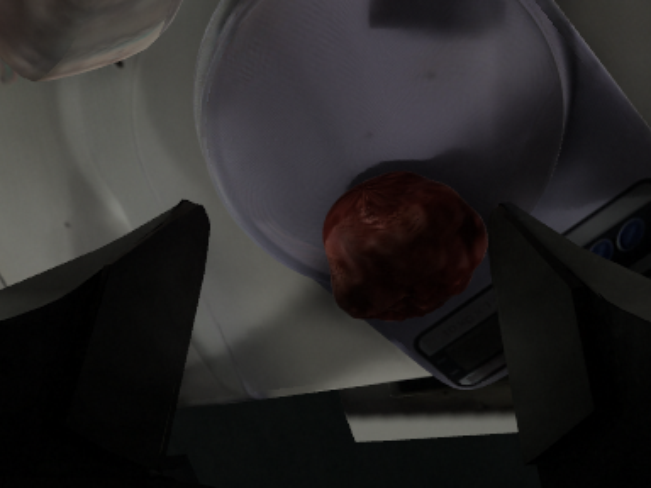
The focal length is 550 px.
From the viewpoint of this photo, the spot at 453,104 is 0.213 m away.
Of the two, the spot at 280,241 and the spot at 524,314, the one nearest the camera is the spot at 524,314.
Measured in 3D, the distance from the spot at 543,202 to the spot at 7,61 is 0.210 m.
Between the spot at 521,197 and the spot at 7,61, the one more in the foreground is the spot at 7,61.
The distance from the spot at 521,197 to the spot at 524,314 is 0.125 m.
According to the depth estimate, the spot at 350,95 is 0.214 m from the camera.
